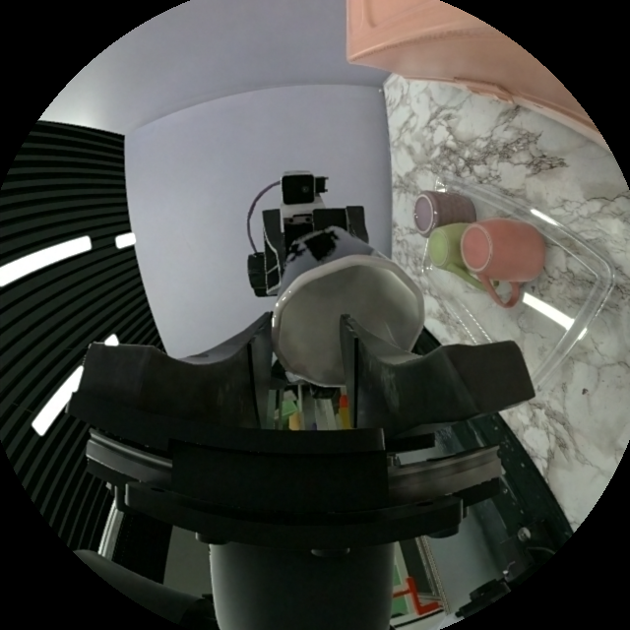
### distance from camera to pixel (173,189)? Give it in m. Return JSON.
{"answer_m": 0.617}

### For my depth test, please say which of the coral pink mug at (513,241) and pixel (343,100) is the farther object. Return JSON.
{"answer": "pixel (343,100)"}

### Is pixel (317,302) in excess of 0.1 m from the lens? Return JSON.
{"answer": true}

